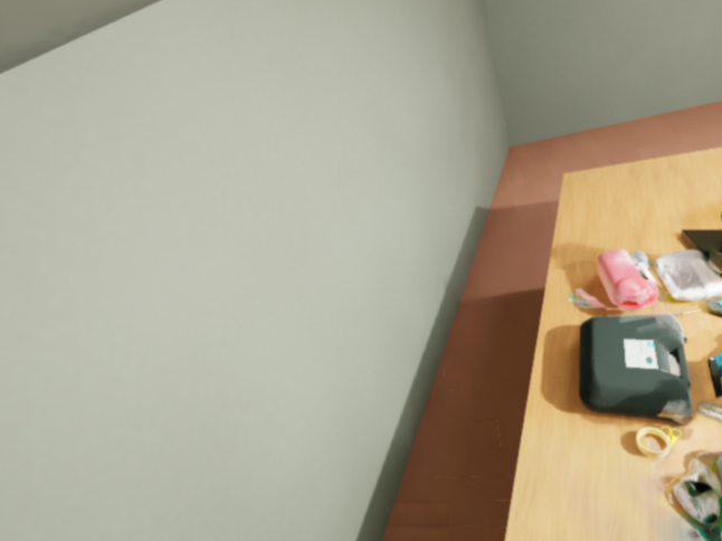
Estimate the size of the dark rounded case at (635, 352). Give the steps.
Physical size ≈ 38.7 cm
Opposite edges: (635, 315), (635, 417)
Size in pixels = 417 − 315 = 102 px
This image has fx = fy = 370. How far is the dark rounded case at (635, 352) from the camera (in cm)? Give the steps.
Distance = focal length × physical size ÷ size in pixels = 370 × 38.7 ÷ 102 = 140.4 cm
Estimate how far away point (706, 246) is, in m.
1.611
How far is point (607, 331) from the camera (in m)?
1.428
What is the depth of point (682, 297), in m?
1.485
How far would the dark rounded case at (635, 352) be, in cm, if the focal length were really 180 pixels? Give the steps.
Distance = focal length × physical size ÷ size in pixels = 180 × 38.7 ÷ 102 = 68.3 cm
